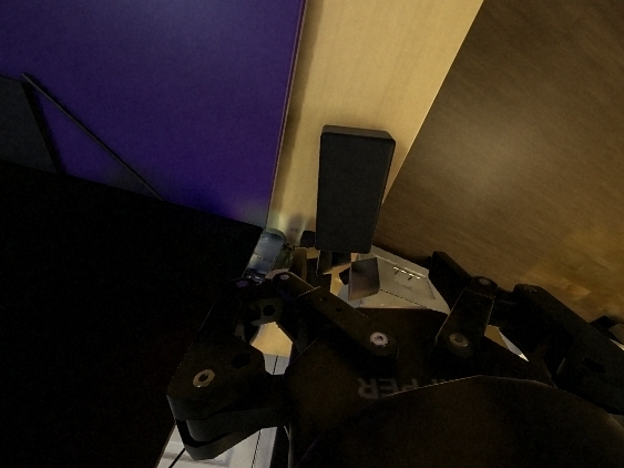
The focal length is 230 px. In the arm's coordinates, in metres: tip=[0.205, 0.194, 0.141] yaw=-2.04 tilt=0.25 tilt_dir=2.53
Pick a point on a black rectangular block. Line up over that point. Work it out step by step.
Black rectangular block: pixel (359, 175)
Going straight down, the gripper lands at: (358, 193)
Offset right in the image: about -0.001 m
Offset up in the image: about 0.021 m
Image right, in the arm's axes = (cos(yaw), sin(yaw)) = (cos(-2.04), sin(-2.04)) = (-0.452, -0.892)
Image up, in the arm's axes = (-sin(yaw), cos(yaw)) = (0.892, -0.452)
Move = offset right * image right + offset up * image up = -0.001 * (-0.452, -0.892) + 0.021 * (0.892, -0.452) = (0.019, -0.009) m
Target = tip + move = (0.205, 0.194) + (0.019, -0.009) = (0.224, 0.185) m
Distance to move = sqrt(0.019^2 + (-0.009)^2) = 0.021 m
Lined up already (within 0.02 m)? 0.021 >= 0.02, so no
